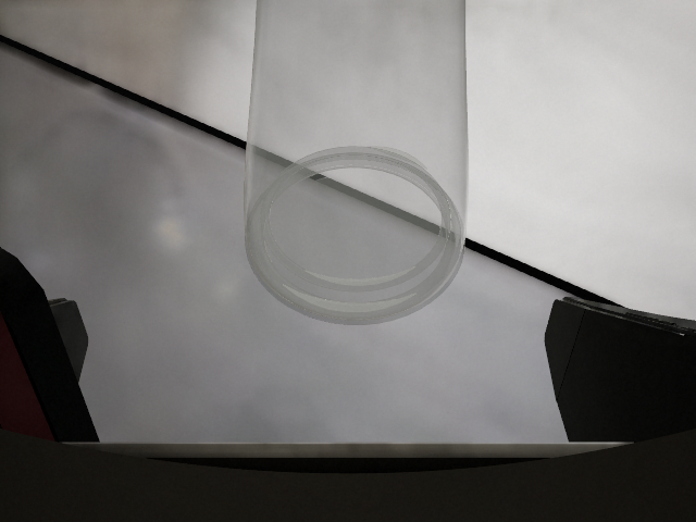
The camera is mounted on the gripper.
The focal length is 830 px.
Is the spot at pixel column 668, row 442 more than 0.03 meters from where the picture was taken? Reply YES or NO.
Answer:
NO
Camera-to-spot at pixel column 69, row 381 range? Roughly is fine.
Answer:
Somewhere near 0.04 meters.
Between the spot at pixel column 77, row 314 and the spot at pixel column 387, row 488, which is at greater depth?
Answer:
The spot at pixel column 77, row 314, I'd say.
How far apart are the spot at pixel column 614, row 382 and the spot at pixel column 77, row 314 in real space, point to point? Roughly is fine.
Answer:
0.09 meters or so.
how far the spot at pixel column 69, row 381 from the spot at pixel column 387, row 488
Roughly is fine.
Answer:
Around 0.03 meters.
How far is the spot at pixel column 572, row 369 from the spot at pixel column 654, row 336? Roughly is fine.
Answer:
About 0.03 meters.
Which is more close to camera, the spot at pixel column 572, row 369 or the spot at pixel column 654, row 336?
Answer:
the spot at pixel column 654, row 336
